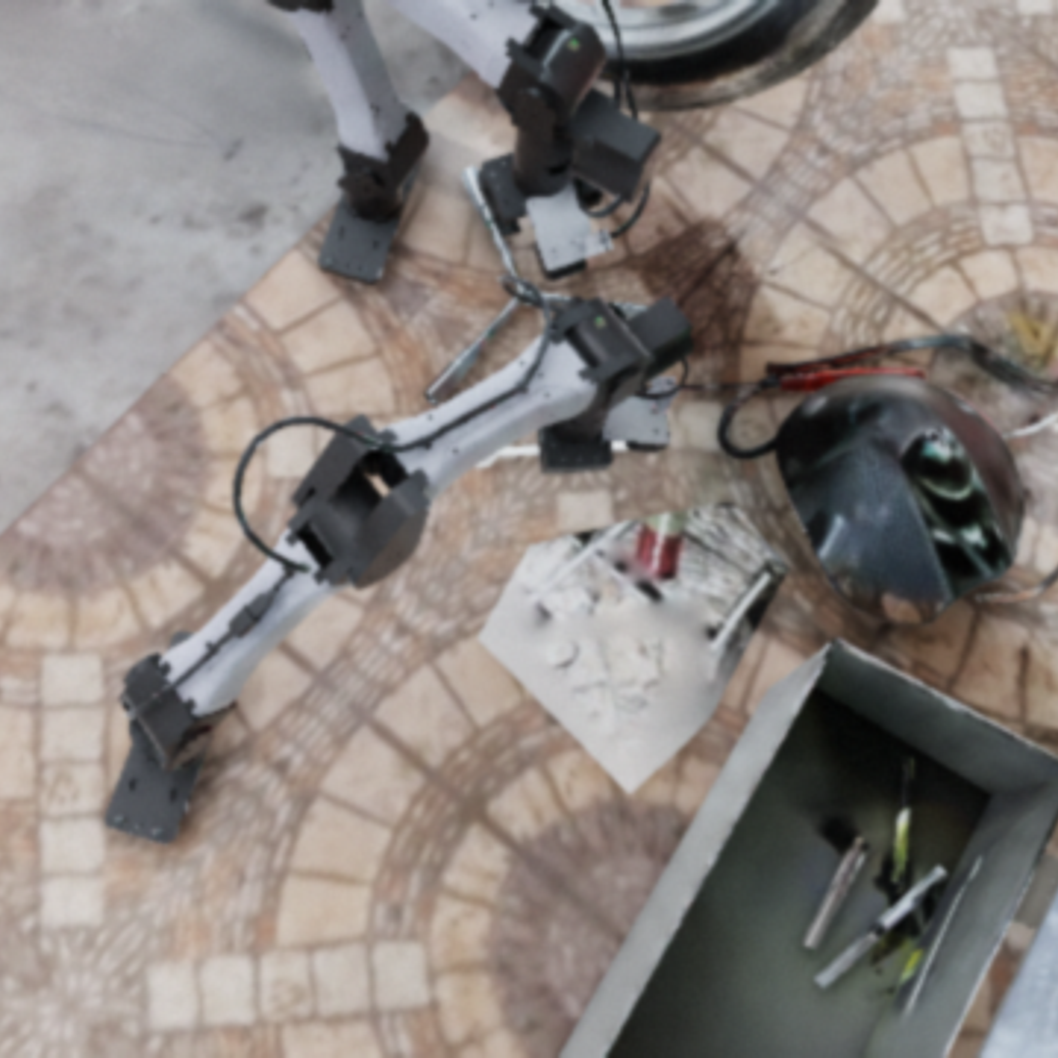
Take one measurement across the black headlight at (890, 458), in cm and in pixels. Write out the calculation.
Actual size ≈ 26.3 cm
Edge pixels: (869, 614), (903, 373)
Size in the image = √((903 − 869)² + (614 − 373)²) = 243 px
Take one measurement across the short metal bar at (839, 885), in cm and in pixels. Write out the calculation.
Actual size ≈ 10.9 cm
Edge pixels: (807, 949), (863, 840)
Size in the image = √((863 − 807)² + (949 − 840)²) = 123 px
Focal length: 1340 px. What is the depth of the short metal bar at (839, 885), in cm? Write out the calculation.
Depth = focal length × actual size / size in the image = 1340 × 10.9 / 123 = 118.7 cm
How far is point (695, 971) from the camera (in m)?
1.18
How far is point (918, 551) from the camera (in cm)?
132.9
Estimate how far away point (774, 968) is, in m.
1.19
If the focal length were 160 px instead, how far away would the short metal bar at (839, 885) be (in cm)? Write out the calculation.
Depth = focal length × actual size / size in the image = 160 × 10.9 / 123 = 14.2 cm
